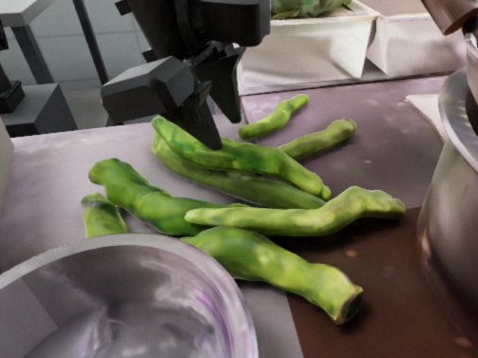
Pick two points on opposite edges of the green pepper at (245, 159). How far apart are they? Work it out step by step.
Physical size ≈ 18.3 cm
Opposite edges: (160, 136), (322, 180)
Size in the image = √((322 − 160)² + (180 − 136)²) = 168 px
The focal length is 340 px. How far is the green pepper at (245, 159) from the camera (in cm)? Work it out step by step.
Depth = focal length × physical size / size in the image = 340 × 18.3 / 168 = 37.0 cm
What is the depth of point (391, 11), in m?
0.722
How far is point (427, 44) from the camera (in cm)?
61.0
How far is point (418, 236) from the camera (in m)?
0.326
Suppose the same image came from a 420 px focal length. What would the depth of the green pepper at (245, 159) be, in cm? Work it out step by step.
Depth = focal length × physical size / size in the image = 420 × 18.3 / 168 = 45.8 cm
